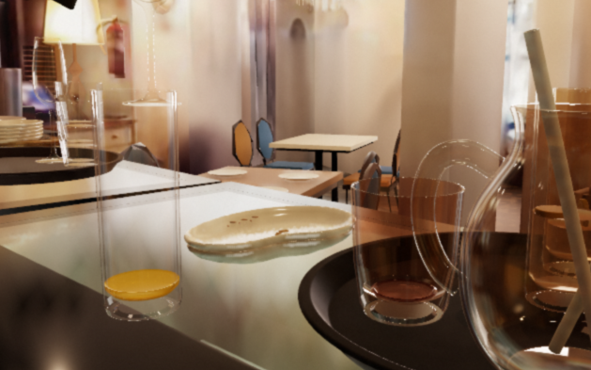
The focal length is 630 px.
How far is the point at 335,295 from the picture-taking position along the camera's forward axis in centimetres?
51.0

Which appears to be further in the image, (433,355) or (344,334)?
(344,334)

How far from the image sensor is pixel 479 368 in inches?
14.94

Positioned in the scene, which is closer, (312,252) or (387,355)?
(387,355)

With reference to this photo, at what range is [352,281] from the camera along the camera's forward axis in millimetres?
541

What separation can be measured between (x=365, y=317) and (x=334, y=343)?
3.43 inches

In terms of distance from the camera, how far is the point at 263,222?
0.70m

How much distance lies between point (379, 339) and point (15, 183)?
0.78 m

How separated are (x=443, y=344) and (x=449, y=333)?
0.02m

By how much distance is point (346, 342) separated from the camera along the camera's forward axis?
14.89 inches

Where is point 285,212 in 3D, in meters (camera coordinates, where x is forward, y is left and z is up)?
(0.722, 0.011, -0.031)

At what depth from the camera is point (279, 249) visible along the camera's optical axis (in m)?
0.61

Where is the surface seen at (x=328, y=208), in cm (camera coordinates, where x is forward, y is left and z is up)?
(72.0, -3.8, -2.7)

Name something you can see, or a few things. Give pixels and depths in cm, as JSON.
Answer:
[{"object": "kidney shaped plate", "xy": [265, 223], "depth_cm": 70.1}, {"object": "straw", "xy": [546, 87], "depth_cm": 31.6}, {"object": "tall glass", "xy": [139, 293], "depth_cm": 46.9}]

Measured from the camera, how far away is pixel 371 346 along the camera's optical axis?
413 mm

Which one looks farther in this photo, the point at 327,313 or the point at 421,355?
the point at 327,313

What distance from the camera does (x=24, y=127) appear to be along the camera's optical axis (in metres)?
1.44

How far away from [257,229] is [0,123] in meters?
1.05
